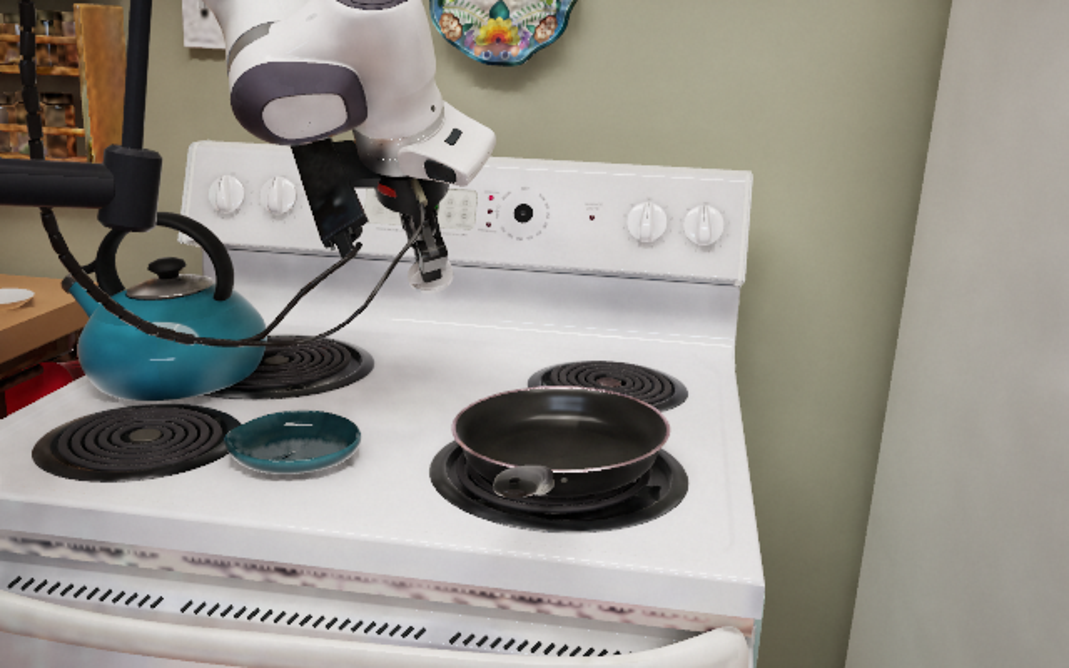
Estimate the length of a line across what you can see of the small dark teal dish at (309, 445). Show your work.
Real size ~ 12.7 cm
Opposite edges: (223, 442), (360, 442)
Size in the image = 360 - 223 = 137 px
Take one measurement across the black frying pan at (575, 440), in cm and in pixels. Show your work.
Real size ~ 19.7 cm
Opposite edges: (457, 443), (667, 438)
Size in the image = sqrt((667 - 457)**2 + (443 - 438)**2) = 210 px
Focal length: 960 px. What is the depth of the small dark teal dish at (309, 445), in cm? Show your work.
Distance = focal length * real size / size in the image = 960 * 12.7 / 137 = 89.0 cm
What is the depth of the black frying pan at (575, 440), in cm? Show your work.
Distance = focal length * real size / size in the image = 960 * 19.7 / 210 = 90.1 cm
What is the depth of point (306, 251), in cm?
132.0
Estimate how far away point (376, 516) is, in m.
0.819
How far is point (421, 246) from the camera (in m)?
0.955
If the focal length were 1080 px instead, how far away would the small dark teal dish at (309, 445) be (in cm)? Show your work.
Distance = focal length * real size / size in the image = 1080 * 12.7 / 137 = 100.1 cm
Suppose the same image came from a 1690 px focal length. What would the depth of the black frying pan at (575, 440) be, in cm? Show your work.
Distance = focal length * real size / size in the image = 1690 * 19.7 / 210 = 158.5 cm
